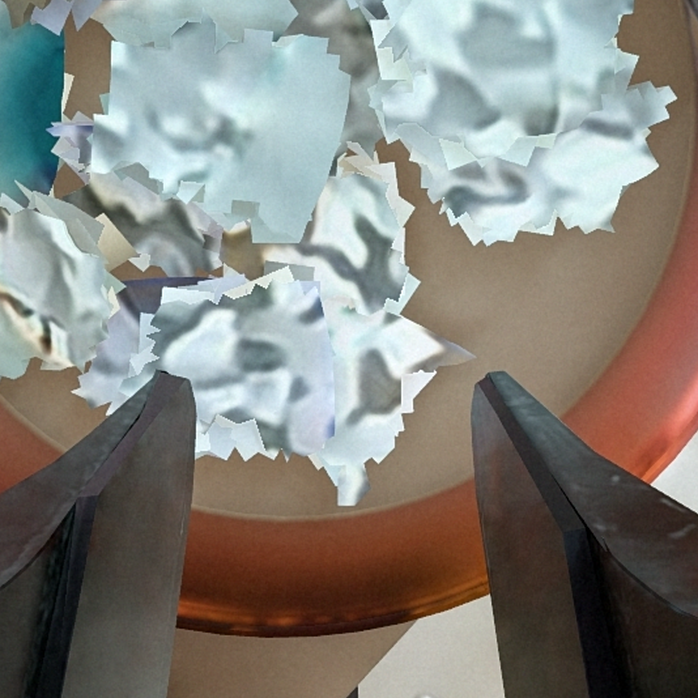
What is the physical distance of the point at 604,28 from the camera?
0.250 m

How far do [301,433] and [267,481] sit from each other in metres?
0.054

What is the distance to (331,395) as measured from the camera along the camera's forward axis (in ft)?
1.025

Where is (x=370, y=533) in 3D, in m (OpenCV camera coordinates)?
(0.008, 0.066, 0.336)

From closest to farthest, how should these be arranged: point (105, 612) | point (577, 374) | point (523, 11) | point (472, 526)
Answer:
point (105, 612) < point (523, 11) < point (472, 526) < point (577, 374)

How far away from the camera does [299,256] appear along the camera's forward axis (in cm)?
31.8

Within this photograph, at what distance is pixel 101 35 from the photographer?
307 mm

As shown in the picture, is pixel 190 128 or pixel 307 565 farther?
pixel 307 565

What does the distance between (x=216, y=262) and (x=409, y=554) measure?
4.65 inches

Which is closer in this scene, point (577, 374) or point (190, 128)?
point (190, 128)

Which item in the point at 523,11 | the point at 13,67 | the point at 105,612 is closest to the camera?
the point at 105,612

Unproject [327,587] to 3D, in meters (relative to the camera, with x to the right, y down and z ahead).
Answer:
(-0.007, 0.078, 0.304)

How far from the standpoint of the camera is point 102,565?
96mm

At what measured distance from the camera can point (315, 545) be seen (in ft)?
1.092

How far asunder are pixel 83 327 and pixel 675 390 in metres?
0.186

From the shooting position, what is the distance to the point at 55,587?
0.089 metres

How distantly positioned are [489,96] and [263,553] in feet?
0.563

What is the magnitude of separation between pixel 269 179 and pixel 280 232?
0.015 meters

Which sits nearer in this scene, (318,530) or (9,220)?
(9,220)

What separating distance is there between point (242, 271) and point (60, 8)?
0.319 ft

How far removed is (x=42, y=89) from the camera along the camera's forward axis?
0.956ft

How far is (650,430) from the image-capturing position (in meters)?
0.286

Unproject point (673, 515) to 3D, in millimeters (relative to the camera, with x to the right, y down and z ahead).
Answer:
(31, 16, 90)
